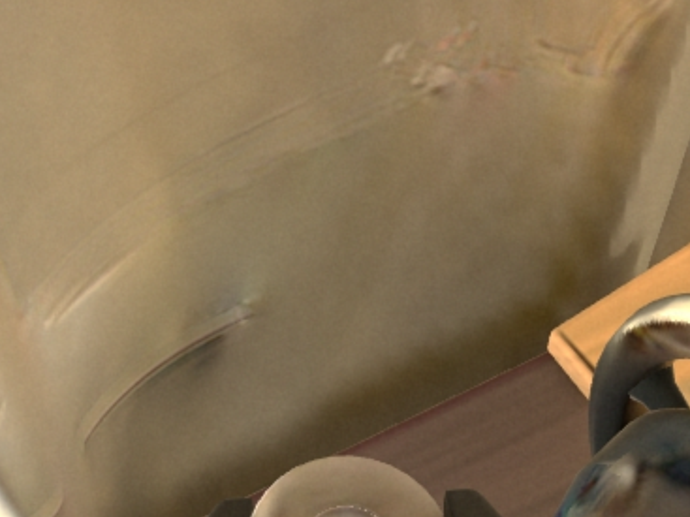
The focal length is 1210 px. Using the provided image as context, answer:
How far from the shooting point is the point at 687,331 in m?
0.23

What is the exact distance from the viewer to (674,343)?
240 mm

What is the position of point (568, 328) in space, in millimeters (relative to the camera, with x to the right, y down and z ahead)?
(84, 26, 460)

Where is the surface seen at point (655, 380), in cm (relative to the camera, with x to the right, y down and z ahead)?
(6.8, 2.7, 26.8)

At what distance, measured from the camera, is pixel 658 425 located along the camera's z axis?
0.735ft

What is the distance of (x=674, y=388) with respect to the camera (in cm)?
26.8

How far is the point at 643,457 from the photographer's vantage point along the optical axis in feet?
0.71

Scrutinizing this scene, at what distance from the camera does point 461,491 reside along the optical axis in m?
0.11

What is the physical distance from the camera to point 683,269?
0.47 m

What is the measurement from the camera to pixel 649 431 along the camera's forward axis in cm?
22.4

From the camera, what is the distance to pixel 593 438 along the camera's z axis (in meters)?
0.29
